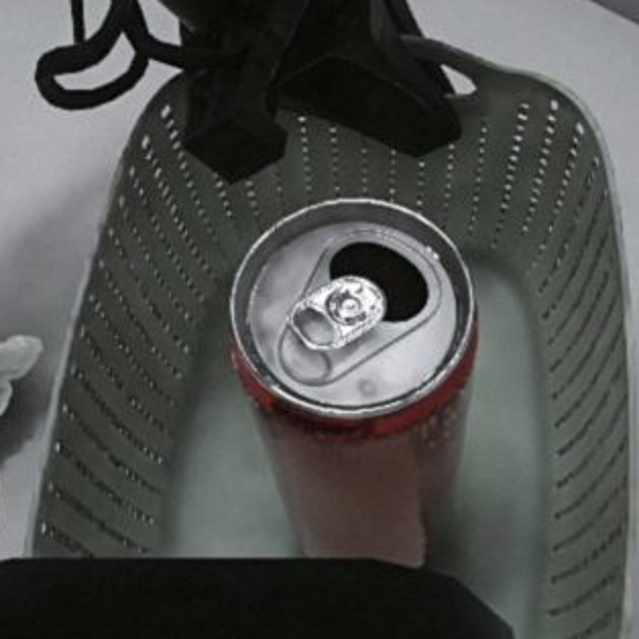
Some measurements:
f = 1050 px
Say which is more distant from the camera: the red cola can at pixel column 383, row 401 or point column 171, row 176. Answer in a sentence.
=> Depth comparison of the red cola can at pixel column 383, row 401 and point column 171, row 176: the farther is point column 171, row 176.
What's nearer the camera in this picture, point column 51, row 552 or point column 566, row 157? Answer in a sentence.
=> Measured from the camera, the closer of point column 51, row 552 and point column 566, row 157 is point column 51, row 552.
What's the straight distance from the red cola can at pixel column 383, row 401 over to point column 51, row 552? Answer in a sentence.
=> The estimated distance from point column 51, row 552 to the red cola can at pixel column 383, row 401 is 4.3 inches.
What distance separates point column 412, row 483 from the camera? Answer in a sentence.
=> From the lens, point column 412, row 483 is about 10.3 inches away.
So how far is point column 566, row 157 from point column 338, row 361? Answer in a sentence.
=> Measured in 3D, the distance from point column 566, row 157 to point column 338, row 361 is 5.8 inches.
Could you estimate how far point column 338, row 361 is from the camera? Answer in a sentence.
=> Measured from the camera, point column 338, row 361 is 9.0 inches away.
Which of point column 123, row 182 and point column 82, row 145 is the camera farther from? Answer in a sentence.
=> Of point column 123, row 182 and point column 82, row 145, the one farther from the camera is point column 82, row 145.
